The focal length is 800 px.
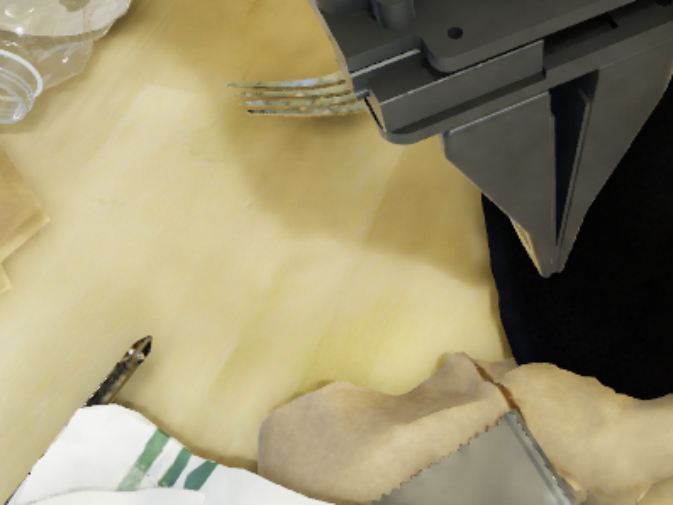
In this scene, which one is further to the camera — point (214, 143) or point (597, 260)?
point (214, 143)

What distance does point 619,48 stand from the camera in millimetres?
133

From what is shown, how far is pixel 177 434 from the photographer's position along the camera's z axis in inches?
10.44

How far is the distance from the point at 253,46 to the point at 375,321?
14.9 cm

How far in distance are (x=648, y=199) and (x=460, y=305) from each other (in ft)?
0.240

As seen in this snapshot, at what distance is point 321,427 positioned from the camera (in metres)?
0.235

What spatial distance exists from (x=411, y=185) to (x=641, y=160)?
85 millimetres

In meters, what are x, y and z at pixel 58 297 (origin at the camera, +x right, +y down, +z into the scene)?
(-0.092, 0.016, 0.307)

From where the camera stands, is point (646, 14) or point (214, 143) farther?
point (214, 143)

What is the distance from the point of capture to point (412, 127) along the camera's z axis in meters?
0.133

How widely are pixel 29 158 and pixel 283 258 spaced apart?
120 mm

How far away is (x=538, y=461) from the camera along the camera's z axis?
206mm

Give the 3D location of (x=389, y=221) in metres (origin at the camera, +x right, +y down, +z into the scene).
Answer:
(0.020, -0.011, 0.291)

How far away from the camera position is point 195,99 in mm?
348

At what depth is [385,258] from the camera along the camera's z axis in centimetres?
28.3

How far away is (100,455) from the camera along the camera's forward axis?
24.8 centimetres

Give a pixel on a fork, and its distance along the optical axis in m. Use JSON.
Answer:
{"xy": [350, 100], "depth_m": 0.322}
